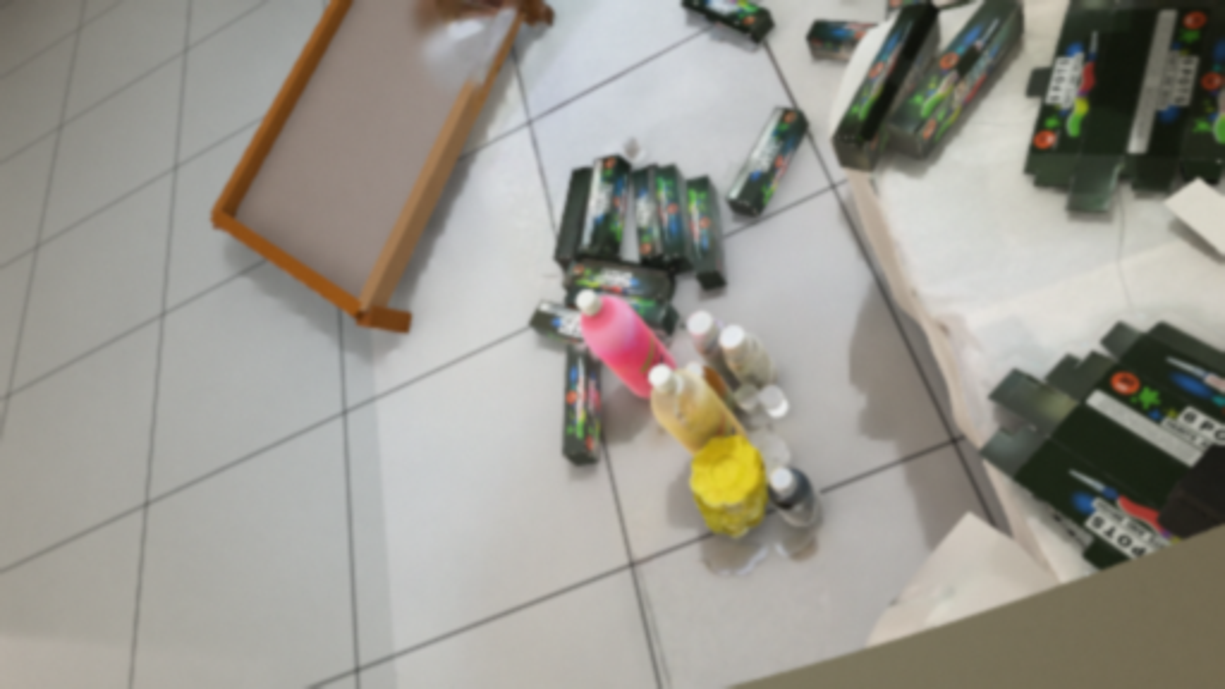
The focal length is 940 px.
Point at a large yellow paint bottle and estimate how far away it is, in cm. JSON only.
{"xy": [683, 407], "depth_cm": 100.5}
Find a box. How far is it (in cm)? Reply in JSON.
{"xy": [776, 161], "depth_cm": 128.2}
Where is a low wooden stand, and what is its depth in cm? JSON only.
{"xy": [364, 68], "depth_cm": 176.1}
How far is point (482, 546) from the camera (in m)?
1.24
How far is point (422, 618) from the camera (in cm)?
122.4
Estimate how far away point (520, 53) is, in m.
1.68
